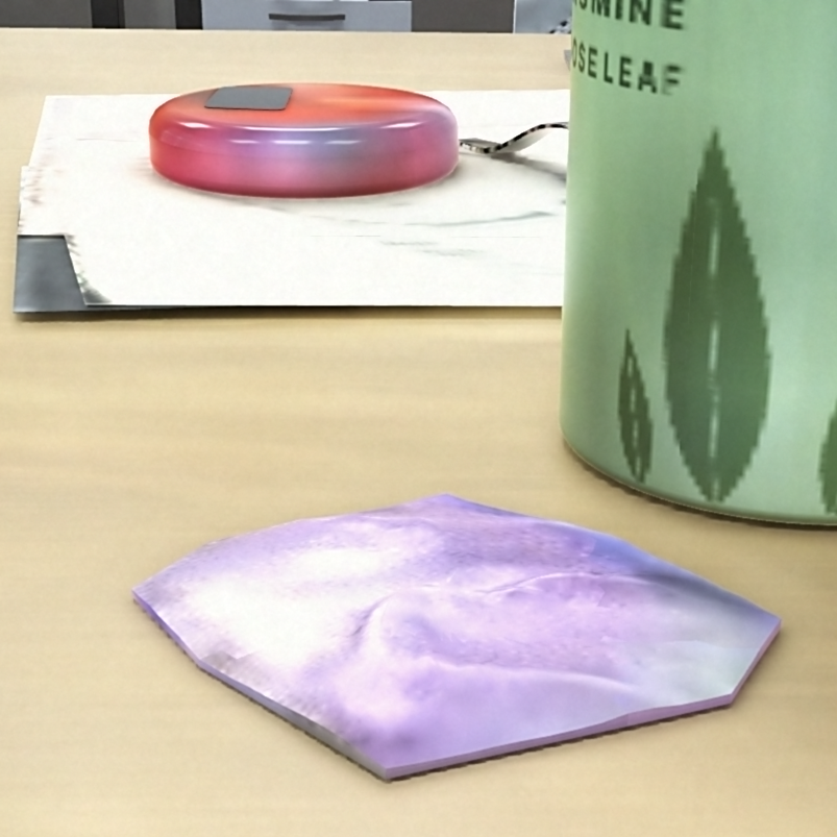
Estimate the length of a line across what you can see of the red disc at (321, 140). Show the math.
Actual size ≈ 8.9 cm
Endpoints: (149, 140), (458, 140)
Size in pixels = 458 - 149 = 309 px
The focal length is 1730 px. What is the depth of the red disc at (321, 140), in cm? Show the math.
Distance from the camera = focal length * actual size / size in pixels = 1730 * 8.9 / 309 = 49.8 cm
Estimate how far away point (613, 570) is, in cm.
25.7
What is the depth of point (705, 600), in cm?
24.9
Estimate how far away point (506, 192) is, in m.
0.493
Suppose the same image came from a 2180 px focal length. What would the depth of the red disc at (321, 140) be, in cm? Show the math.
Distance from the camera = focal length * actual size / size in pixels = 2180 * 8.9 / 309 = 62.8 cm
